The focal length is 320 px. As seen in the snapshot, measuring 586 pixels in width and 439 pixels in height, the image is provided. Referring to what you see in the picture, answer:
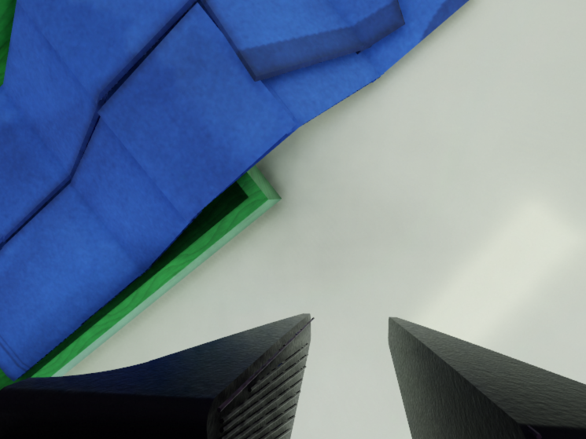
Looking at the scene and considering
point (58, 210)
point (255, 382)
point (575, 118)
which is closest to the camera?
point (255, 382)

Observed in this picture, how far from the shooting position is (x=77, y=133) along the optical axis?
205 millimetres

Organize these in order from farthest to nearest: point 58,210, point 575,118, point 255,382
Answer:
point 58,210 > point 575,118 > point 255,382

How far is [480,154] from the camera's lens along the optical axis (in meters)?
0.19

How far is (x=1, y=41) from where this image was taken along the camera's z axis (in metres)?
0.23

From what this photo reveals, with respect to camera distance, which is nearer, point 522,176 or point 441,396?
point 441,396

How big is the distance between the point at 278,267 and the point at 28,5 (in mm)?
205

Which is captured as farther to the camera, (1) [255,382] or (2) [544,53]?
(2) [544,53]

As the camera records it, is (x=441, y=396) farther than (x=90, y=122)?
No

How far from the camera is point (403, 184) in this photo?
0.20m

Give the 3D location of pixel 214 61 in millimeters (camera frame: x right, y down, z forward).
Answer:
(-39, -80, 166)

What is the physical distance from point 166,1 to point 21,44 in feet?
0.34

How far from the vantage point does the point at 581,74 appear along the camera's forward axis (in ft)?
0.59

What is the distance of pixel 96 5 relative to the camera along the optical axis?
176 mm

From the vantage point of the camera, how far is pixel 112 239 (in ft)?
0.73

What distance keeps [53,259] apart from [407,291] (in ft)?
0.81

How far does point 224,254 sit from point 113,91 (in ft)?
0.38

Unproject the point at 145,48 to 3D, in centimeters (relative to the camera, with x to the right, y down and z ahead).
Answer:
(-7.6, -8.9, 17.4)

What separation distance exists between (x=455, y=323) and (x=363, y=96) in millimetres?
161

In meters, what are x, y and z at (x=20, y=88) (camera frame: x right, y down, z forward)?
(-0.175, -0.084, 0.218)

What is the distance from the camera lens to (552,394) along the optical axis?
0.04 m

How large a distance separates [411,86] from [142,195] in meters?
0.18

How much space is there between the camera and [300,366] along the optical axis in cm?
9.5
